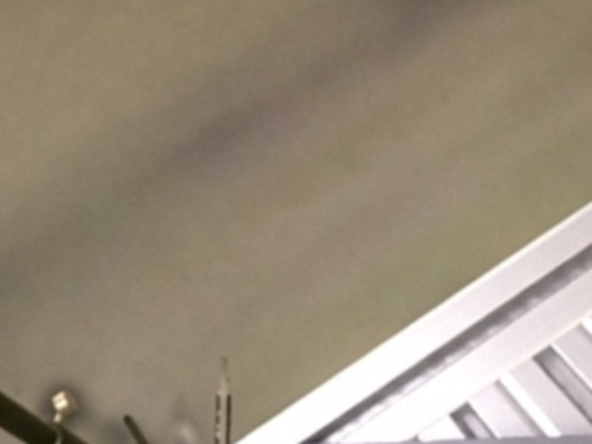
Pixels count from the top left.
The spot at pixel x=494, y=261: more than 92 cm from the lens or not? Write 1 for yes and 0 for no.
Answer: 1
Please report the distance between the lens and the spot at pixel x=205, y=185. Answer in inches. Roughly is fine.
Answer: 55
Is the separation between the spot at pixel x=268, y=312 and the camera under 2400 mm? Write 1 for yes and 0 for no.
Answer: 1
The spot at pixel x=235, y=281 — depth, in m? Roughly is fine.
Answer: 1.28
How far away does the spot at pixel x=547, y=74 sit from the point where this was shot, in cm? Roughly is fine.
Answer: 135
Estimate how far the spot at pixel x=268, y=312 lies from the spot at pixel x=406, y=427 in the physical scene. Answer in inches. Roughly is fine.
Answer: 36
